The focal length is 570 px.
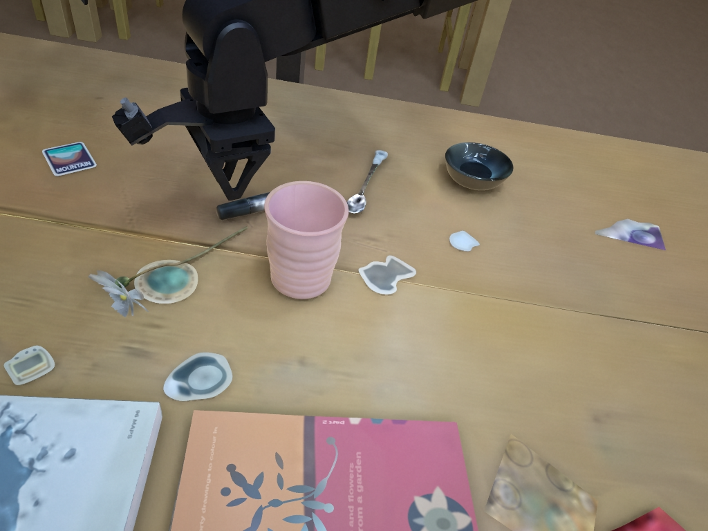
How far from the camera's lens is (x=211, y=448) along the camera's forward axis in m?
0.451

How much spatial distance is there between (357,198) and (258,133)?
205mm

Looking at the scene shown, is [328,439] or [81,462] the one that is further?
[328,439]

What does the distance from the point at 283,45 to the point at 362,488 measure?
38.8cm

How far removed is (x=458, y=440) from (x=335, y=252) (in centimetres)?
20.8

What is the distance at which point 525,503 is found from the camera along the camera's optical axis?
46.7cm

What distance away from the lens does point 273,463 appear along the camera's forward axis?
1.469ft

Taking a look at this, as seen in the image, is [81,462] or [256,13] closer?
[81,462]

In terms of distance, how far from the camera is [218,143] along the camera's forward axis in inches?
20.78

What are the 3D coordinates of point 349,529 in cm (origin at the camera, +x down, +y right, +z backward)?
(19.5, -0.3, -41.9)

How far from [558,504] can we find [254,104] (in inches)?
17.38

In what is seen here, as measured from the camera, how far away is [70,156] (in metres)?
0.711

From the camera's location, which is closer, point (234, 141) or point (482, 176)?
point (234, 141)

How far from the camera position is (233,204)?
2.157 feet

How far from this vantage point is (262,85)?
0.525 metres

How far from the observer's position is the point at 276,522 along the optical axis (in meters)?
0.417

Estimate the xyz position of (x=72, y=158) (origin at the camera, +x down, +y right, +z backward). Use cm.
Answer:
(-13.3, -35.1, -70.8)
